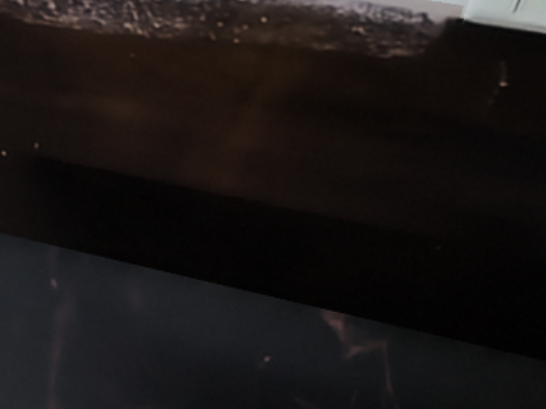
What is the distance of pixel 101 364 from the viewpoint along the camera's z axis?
0.602 m

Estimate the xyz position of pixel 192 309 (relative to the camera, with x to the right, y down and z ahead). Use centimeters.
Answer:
(-6.9, 8.8, 63.8)

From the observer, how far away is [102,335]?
618mm

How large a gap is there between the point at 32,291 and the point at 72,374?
88mm

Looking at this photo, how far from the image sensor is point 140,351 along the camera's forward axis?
2.005 ft

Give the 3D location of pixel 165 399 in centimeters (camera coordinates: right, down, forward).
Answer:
(-8.5, 15.0, 58.9)

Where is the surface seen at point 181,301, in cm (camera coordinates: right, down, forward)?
(-7.8, 8.2, 64.1)

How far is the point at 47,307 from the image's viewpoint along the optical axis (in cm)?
62.9

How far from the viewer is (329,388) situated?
0.604 meters

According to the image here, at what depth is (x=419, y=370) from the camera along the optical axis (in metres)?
0.619

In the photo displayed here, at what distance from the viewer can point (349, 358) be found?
62.1cm

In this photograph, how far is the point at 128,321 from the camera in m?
0.627

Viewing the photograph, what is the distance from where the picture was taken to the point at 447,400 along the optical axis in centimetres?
60.5
